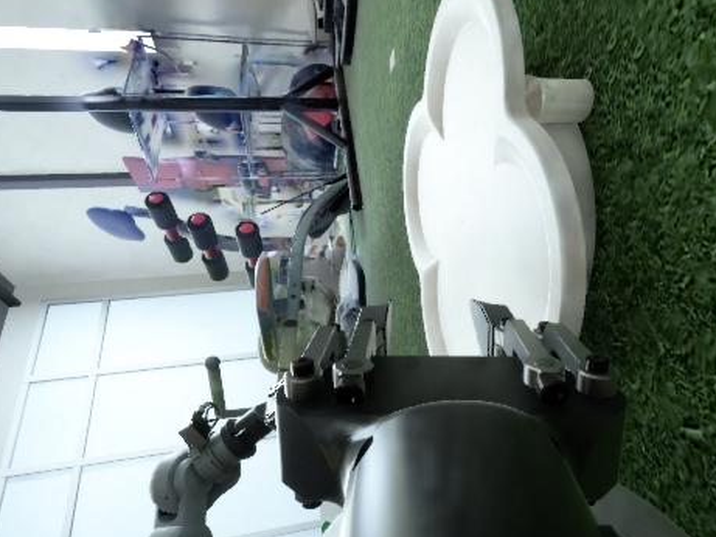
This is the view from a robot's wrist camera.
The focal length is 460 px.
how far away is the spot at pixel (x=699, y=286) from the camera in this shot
274 millimetres
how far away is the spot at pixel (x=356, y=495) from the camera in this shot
83 millimetres
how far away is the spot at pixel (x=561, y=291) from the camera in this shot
295 millimetres
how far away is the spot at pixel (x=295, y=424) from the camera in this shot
116 millimetres
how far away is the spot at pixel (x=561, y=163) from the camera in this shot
307 millimetres
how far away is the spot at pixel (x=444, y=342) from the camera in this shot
636 millimetres
